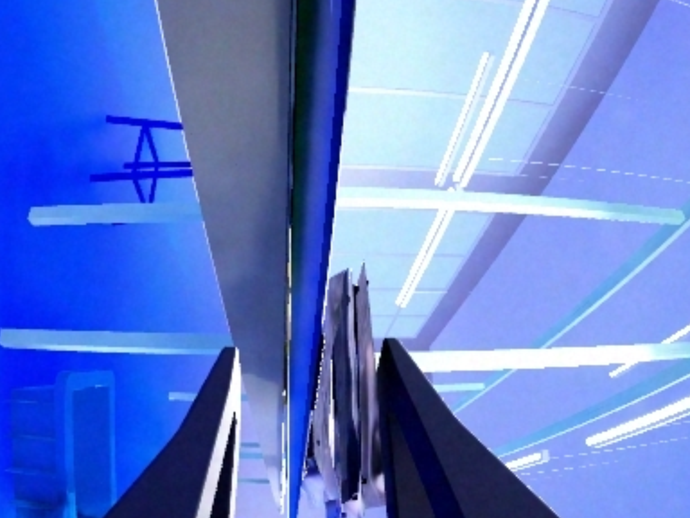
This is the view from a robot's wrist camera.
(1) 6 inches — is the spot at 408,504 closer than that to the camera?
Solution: Yes
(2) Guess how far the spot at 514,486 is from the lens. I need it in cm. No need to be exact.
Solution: Estimated at 7 centimetres.
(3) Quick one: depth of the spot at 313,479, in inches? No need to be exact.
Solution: That's 28 inches.
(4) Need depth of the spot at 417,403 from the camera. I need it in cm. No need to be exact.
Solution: It's about 9 centimetres away.
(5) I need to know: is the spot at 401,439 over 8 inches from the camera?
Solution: No
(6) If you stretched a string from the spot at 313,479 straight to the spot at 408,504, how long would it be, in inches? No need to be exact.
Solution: Estimated: 26 inches.
